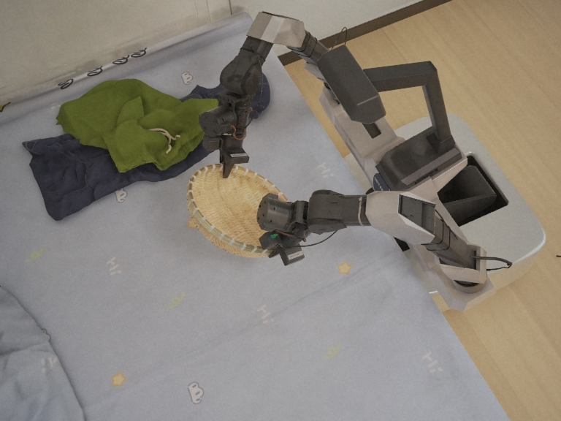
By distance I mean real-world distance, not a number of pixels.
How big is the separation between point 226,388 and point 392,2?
1.734m

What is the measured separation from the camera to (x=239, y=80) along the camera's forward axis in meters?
1.474

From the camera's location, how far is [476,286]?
5.231ft

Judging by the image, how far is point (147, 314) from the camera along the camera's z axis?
5.644ft

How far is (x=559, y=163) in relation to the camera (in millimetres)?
2403

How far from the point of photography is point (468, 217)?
2215 mm

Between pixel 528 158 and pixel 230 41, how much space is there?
3.744 ft

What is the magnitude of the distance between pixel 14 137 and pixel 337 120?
37.98 inches

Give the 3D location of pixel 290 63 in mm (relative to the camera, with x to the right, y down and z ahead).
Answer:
(39, -587, 2680)

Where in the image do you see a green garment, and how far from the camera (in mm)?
(120, 107), 2035 mm

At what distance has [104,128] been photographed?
1985mm

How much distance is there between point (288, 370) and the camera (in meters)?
1.632

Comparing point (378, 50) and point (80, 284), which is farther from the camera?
point (378, 50)

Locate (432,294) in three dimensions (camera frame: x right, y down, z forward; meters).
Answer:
(0.435, 0.241, 1.920)

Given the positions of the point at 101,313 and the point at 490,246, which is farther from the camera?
the point at 490,246

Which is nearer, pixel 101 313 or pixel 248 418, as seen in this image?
pixel 248 418

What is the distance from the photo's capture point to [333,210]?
4.234 feet

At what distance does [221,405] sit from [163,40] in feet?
3.938
